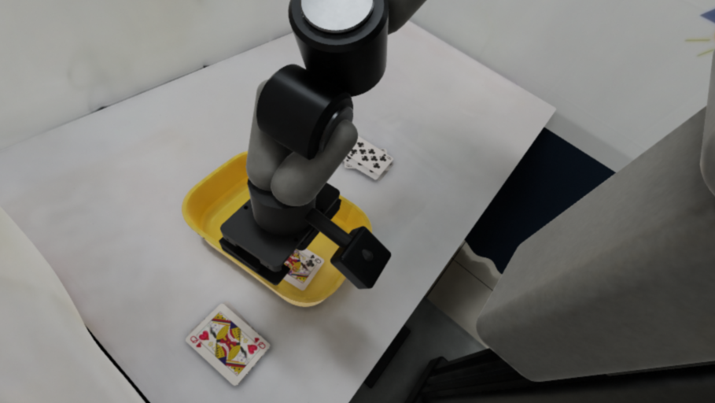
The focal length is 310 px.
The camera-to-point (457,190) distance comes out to 58.7 cm.
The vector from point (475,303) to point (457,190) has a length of 84.9 cm.
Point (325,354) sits 40.1 cm from the camera.
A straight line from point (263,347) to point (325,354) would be 7.7 cm long.
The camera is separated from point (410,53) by 82.1 cm.
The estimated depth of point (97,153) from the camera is 50.7 cm.
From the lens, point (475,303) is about 125.5 cm away.
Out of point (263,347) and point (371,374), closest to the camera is point (263,347).
